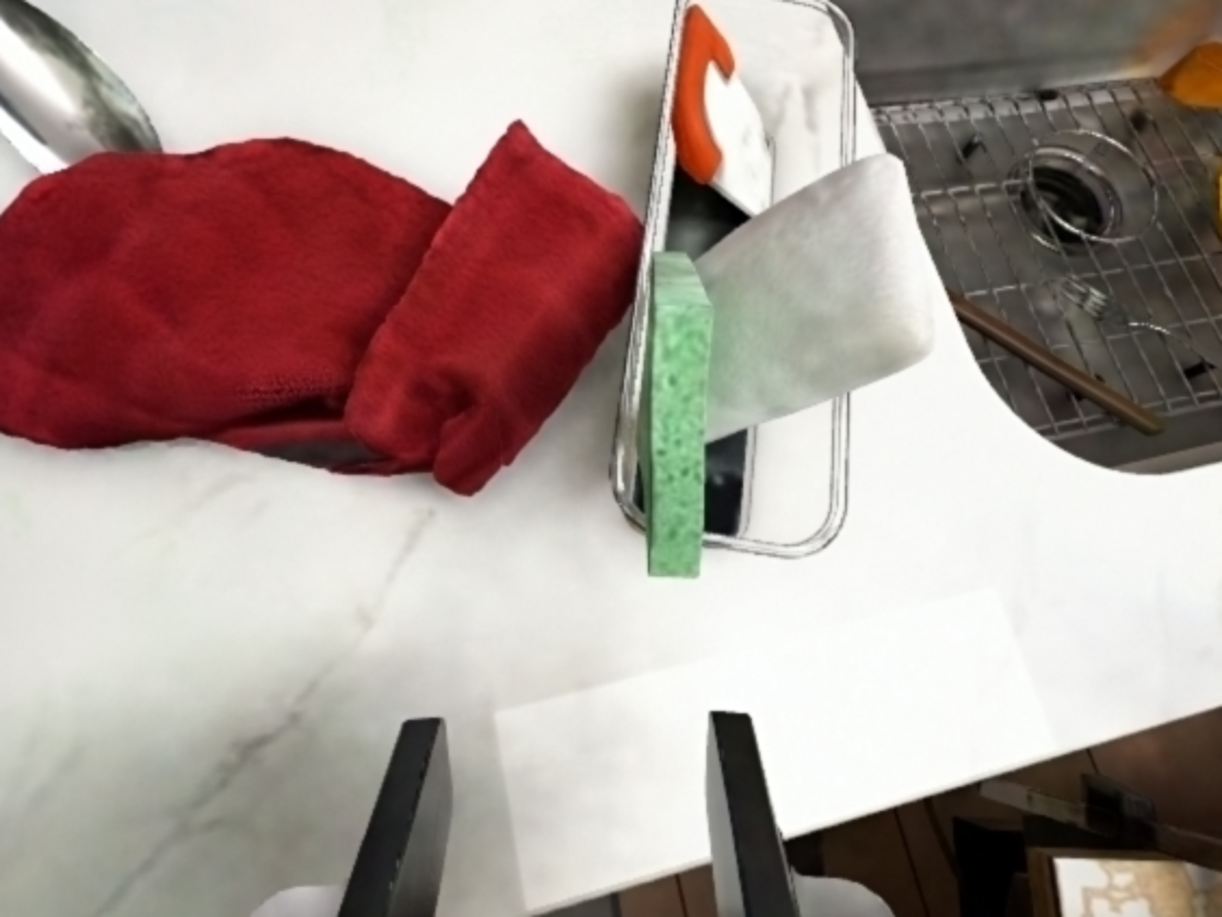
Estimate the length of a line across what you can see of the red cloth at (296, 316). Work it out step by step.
True size ≈ 12.5 cm
Edges: (280, 459), (316, 145)
Size in the image = √((316 - 280)² + (459 - 145)²) = 316 px
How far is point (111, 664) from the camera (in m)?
0.236
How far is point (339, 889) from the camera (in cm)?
9.3
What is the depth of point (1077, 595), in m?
0.283
